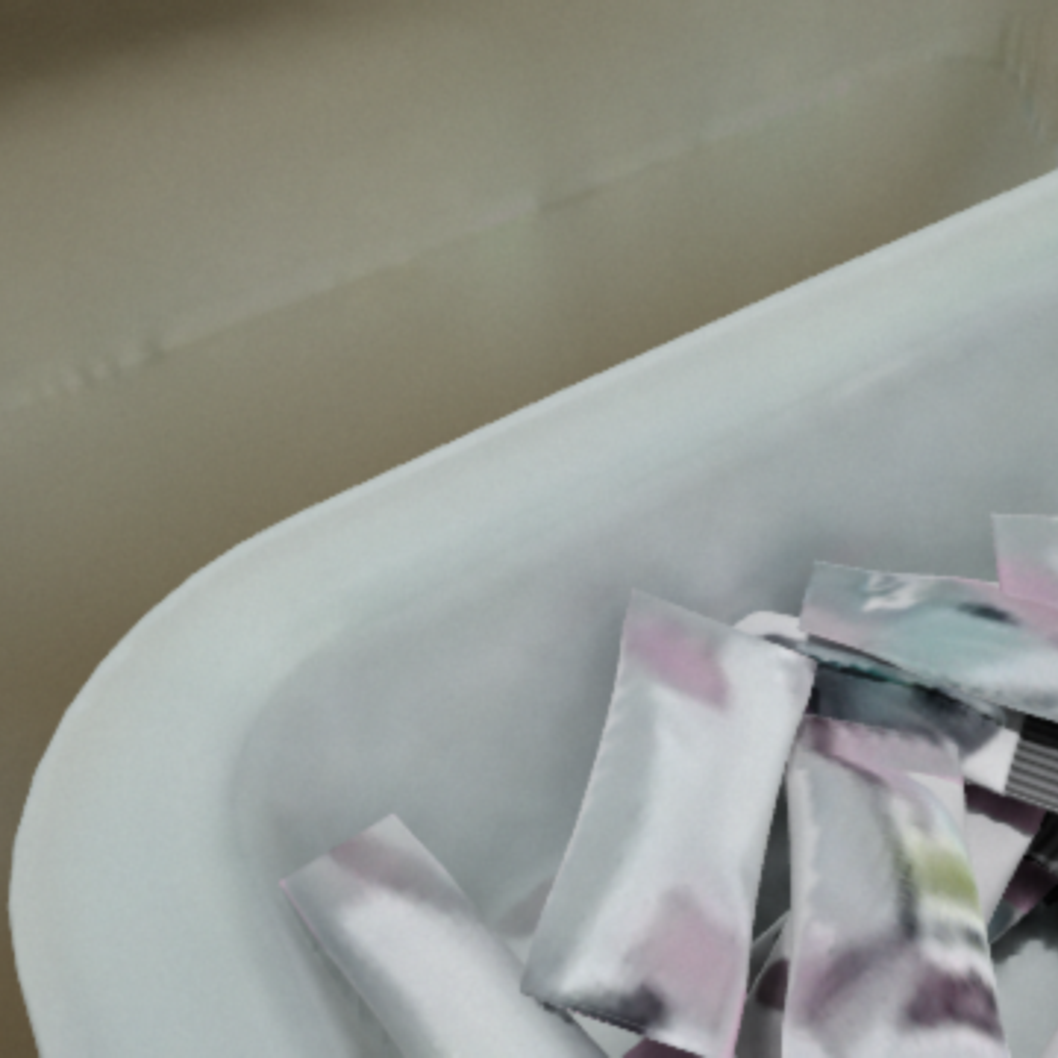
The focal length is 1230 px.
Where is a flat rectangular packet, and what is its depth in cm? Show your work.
Location: (615, 897)
Opposite edges: (585, 798), (763, 850)
Apparent size = √((763 − 585)² + (850 − 798)²) = 185 px
Actual size ≈ 2.1 cm
Depth = focal length × actual size / apparent size = 1230 × 2.1 / 185 = 14.0 cm
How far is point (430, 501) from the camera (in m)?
0.16
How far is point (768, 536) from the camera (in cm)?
18.8
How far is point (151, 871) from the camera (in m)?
0.12
